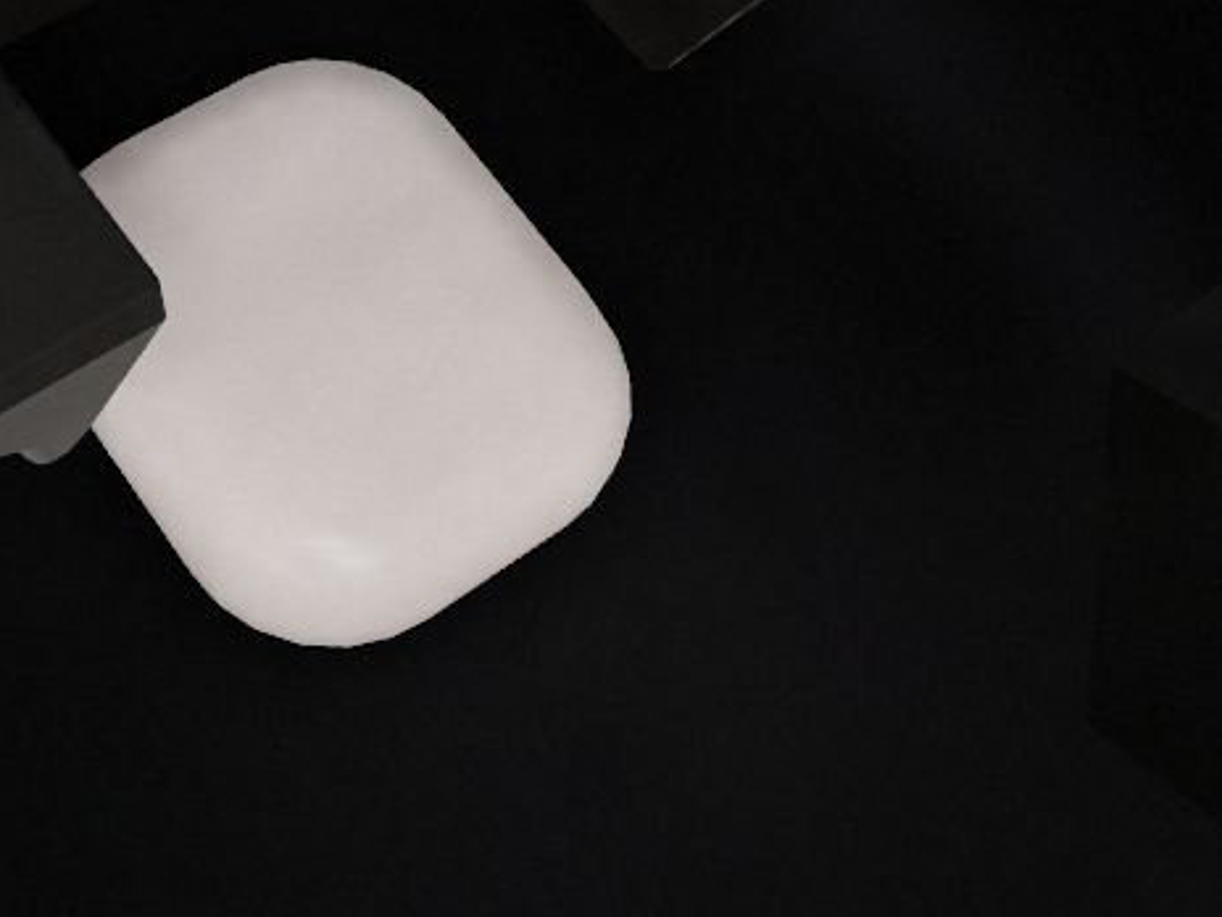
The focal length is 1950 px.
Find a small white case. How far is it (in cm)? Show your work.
Pixel: (343, 396)
Endpoints: (173, 114), (486, 579)
Size in pixels = √((486 − 173)² + (579 − 114)²) = 561 px
Actual size ≈ 5.9 cm
Distance = focal length × actual size / size in pixels = 1950 × 5.9 / 561 = 20.5 cm
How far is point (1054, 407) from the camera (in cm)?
22.5
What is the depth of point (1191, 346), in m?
0.073
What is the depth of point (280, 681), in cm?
20.0
